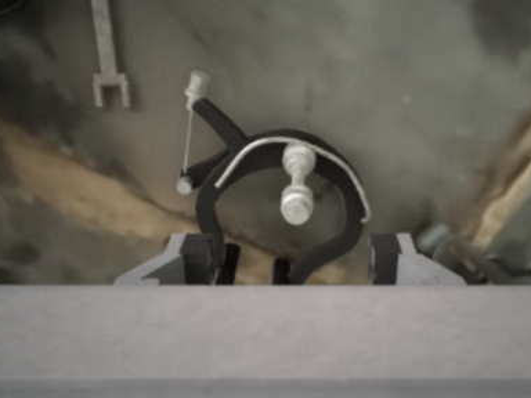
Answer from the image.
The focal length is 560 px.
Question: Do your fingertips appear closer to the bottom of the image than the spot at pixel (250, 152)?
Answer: Yes.

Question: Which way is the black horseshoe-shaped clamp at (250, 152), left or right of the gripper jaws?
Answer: Pretty sure it's left.

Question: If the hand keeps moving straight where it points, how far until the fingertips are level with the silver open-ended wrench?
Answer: Still 12.3 cm.

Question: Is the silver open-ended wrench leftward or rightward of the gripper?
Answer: Left for the silver open-ended wrench.

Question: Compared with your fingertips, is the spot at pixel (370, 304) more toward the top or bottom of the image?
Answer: The spot at pixel (370, 304) is closer to the bottom edge than the fingertips.

